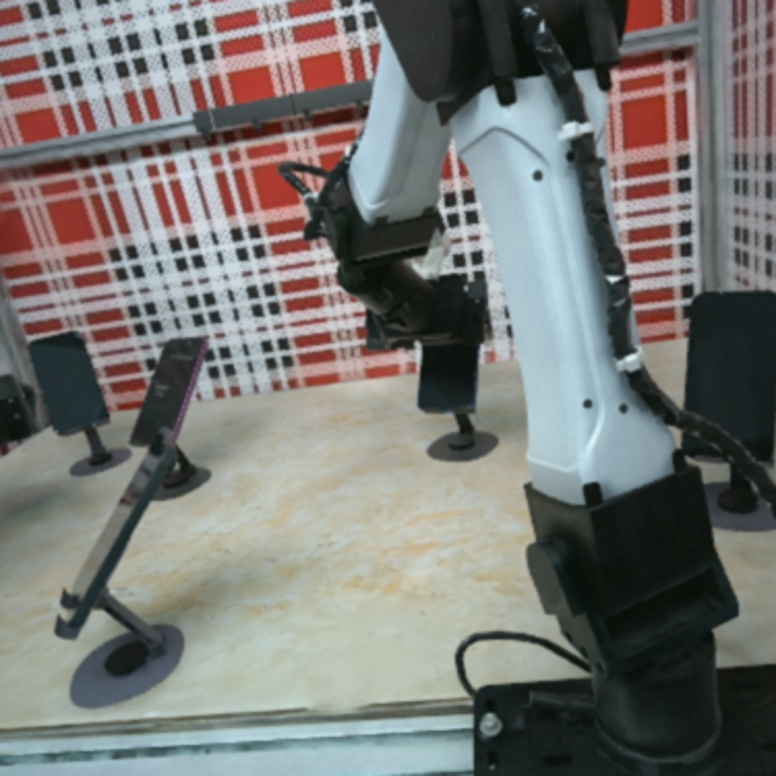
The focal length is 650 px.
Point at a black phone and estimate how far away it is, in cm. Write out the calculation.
Position in the image: (439, 379)
Edges: (420, 376), (477, 380)
Apparent size = √((477 − 420)² + (380 − 376)²) = 57 px
Real size ≈ 7.1 cm
Distance from the camera = focal length × real size ÷ apparent size = 650 × 7.1 ÷ 57 = 81.0 cm
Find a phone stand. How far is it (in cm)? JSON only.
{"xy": [141, 669], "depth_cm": 49.6}
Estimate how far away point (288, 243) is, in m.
1.10
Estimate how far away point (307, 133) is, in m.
1.03
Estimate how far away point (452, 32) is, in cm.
26.9
